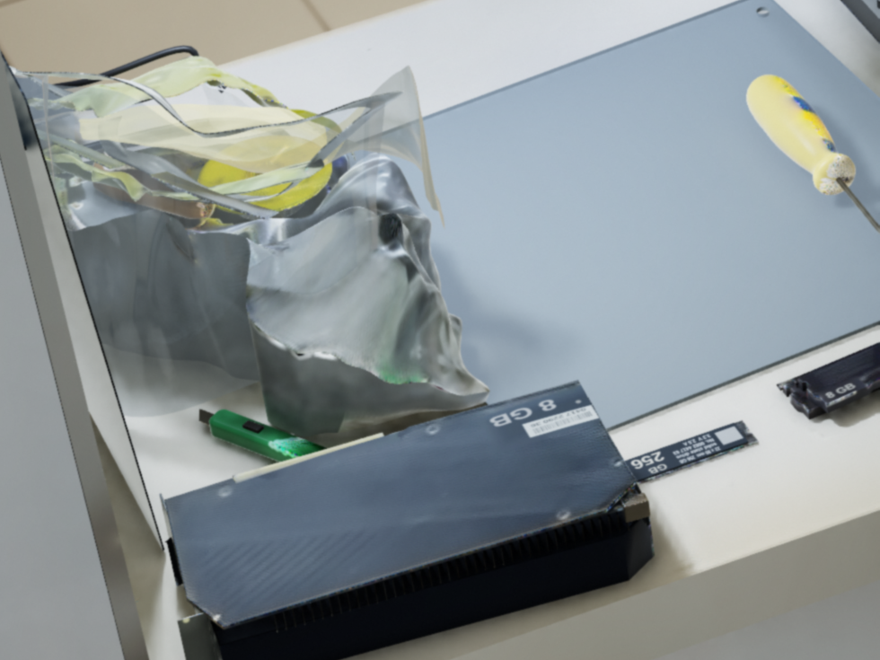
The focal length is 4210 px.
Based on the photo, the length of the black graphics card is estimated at 25 cm.
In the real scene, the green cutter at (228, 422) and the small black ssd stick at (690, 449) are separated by 26 cm, point to point.
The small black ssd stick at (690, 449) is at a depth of 232 cm.
